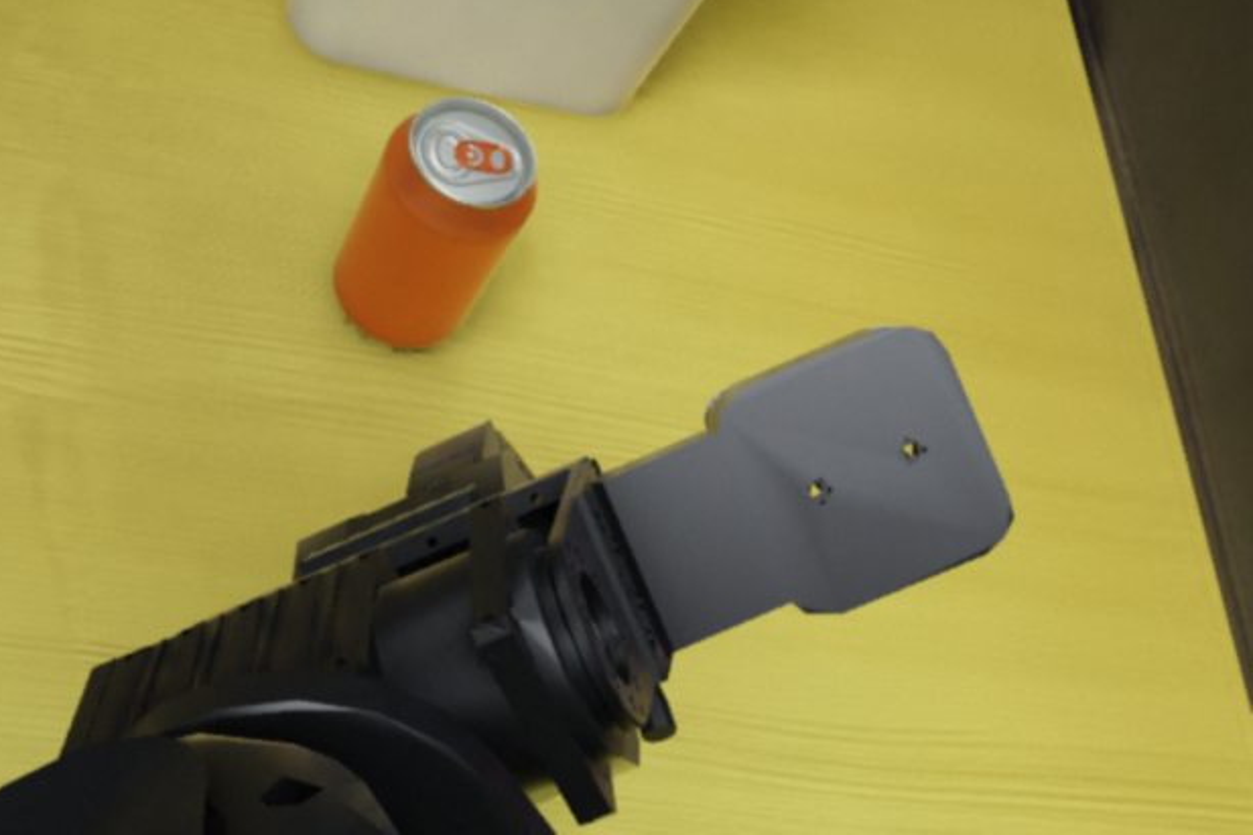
true length of the orange pop can	119 mm
the orange pop can - width	63 mm
the orange pop can camera distance	611 mm
